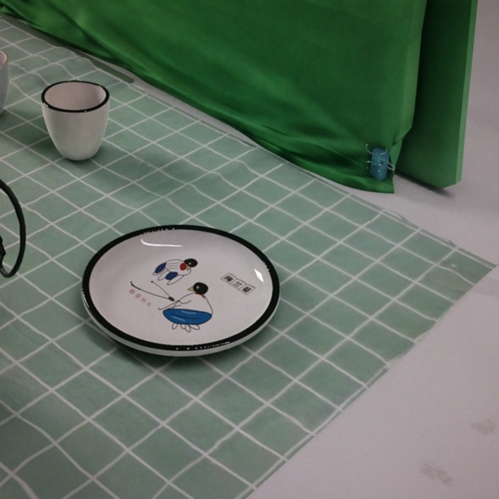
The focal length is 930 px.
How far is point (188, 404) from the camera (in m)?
0.791
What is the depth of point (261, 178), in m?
1.080
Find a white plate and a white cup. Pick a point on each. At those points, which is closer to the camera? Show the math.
White plate: pixel (143, 274), depth ≈ 91.5 cm
White cup: pixel (74, 115), depth ≈ 102.7 cm
Depths: 91.5 < 102.7
Closer to the camera: white plate
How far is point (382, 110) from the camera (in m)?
1.028
